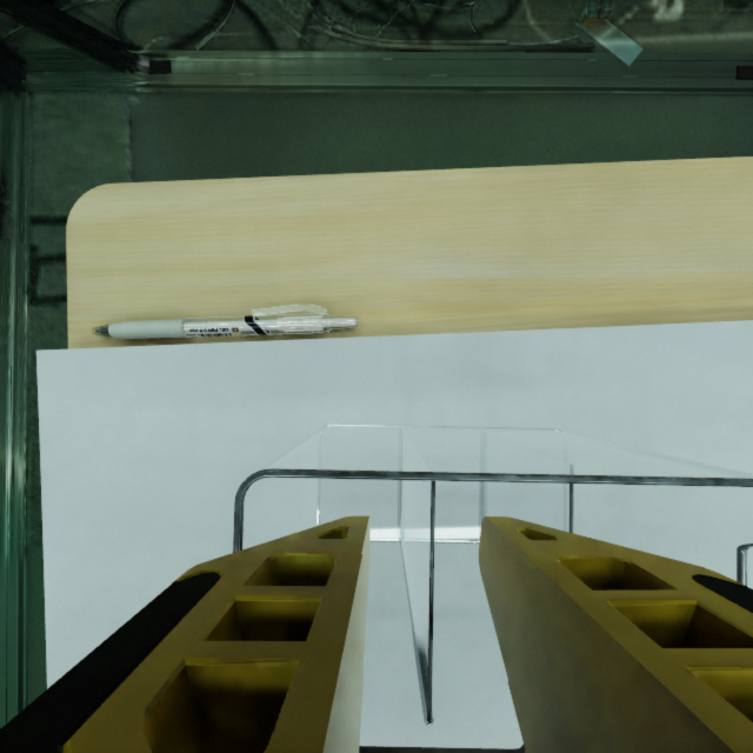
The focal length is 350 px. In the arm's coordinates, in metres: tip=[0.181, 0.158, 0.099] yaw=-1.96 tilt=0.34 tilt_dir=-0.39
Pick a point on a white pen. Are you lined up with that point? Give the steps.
White pen: pixel (242, 324)
Where the gripper would land: (397, 452)
Offset right in the picture ~ -0.082 m
Offset up in the picture ~ 0.067 m
Picture right, in the arm's axes = (cos(yaw), sin(yaw)) = (cos(-1.96), sin(-1.96)) = (-0.379, -0.925)
Picture up, in the arm's axes = (-sin(yaw), cos(yaw)) = (0.925, -0.379)
Move = offset right * picture right + offset up * picture up = -0.082 * (-0.379, -0.925) + 0.067 * (0.925, -0.379) = (0.093, 0.050) m
New position = tip + move = (0.181, 0.158) + (0.093, 0.050) = (0.274, 0.208) m
Distance to move = sqrt(0.093**2 + 0.050**2) = 0.106 m
Lined up (within 0.02 m)? 0.106 >= 0.02, so no
